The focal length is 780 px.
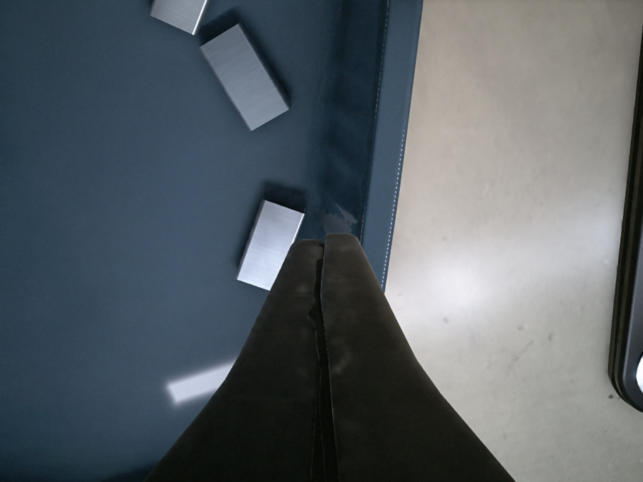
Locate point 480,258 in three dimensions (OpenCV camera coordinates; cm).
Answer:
(4.8, 0.5, 23.5)

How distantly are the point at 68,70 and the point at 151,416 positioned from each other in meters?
0.113

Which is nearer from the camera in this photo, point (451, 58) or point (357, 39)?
point (357, 39)

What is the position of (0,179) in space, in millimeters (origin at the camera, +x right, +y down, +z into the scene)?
(-92, -18, 222)

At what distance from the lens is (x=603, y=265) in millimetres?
236

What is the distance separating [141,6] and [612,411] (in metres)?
0.194

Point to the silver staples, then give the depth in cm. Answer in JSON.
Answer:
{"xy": [254, 80], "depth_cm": 20.5}

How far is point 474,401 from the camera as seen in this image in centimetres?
25.5

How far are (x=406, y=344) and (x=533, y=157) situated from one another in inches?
6.40

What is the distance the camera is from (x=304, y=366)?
70 millimetres

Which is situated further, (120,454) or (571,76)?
(120,454)

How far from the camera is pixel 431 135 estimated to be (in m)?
0.220

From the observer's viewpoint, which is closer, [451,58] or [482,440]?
[451,58]

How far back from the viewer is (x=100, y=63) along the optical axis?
0.686 ft

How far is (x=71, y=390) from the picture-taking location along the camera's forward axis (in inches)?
9.82

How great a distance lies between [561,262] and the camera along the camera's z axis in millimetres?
236

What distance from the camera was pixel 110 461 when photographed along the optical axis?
0.260 metres

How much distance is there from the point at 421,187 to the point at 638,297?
0.240 feet
